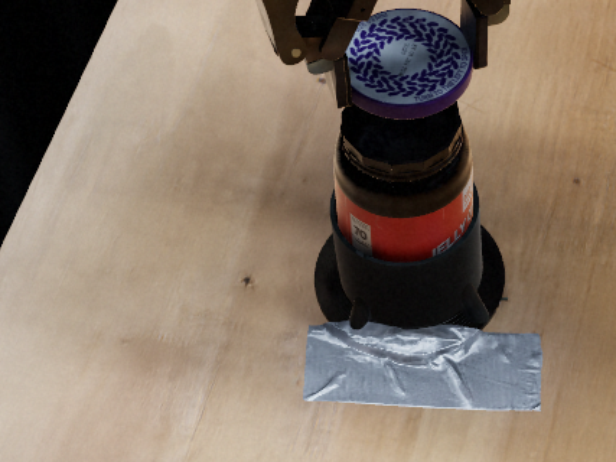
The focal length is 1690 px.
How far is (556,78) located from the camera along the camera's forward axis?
3.359 feet

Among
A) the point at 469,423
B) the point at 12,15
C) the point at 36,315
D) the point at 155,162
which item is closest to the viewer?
the point at 469,423

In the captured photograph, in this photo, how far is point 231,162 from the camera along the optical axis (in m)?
1.003

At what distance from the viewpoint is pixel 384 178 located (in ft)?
2.719

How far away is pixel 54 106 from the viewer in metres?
1.699

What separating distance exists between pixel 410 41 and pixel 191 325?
0.214 meters

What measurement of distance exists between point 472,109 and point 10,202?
734mm

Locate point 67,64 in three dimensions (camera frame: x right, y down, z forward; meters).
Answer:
(-0.240, -0.166, 1.688)

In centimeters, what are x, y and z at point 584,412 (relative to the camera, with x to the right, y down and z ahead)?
(14.4, 9.4, 88.4)

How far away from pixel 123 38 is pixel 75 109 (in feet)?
0.207

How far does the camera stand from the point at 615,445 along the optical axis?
87.1 centimetres

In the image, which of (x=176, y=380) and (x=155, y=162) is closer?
(x=176, y=380)

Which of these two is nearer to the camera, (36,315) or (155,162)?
(36,315)

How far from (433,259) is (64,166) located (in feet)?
0.850

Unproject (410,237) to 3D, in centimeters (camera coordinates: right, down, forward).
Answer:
(5.2, 0.3, 85.7)

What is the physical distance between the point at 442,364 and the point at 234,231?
149mm

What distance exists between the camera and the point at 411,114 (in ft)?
2.636

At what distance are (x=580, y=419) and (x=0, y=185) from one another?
2.795 ft

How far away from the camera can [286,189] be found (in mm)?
988

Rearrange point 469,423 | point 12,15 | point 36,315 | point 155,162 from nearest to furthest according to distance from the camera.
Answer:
point 469,423
point 36,315
point 155,162
point 12,15

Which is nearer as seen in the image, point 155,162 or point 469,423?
point 469,423

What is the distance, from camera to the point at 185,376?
916mm

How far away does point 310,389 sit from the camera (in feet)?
2.968
